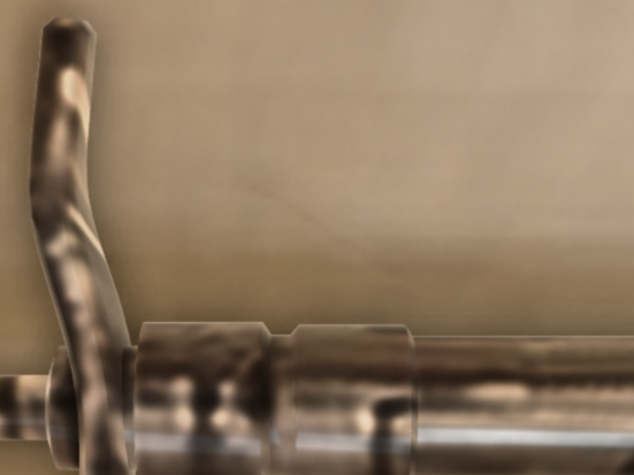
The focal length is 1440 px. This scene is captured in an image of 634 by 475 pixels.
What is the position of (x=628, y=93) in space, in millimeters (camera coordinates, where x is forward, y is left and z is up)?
(134, -29, 13)

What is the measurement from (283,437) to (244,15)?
47 millimetres

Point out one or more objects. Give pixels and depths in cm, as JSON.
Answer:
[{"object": "silver metal syringe", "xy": [258, 385], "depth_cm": 10.0}]

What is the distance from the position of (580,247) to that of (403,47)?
2.5cm

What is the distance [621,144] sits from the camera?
134 mm

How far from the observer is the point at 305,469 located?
0.101 metres

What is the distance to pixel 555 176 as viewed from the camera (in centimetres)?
13.5

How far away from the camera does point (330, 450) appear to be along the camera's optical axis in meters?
0.100

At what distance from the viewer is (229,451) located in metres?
0.100

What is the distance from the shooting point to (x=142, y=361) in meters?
0.100

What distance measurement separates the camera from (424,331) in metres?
0.136

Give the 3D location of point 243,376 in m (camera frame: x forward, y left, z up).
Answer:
(0.100, 0.005, -0.010)

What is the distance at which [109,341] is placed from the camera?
10.0 cm

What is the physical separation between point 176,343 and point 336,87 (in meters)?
0.040
